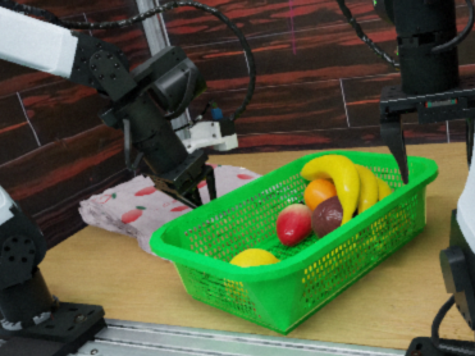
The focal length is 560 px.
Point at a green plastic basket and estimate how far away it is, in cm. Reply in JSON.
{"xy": [266, 293], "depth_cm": 62.1}
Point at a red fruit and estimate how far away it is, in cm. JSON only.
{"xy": [297, 218], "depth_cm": 84.5}
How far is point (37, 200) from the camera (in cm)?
110.7
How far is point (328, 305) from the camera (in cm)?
70.1
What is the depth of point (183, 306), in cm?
76.3
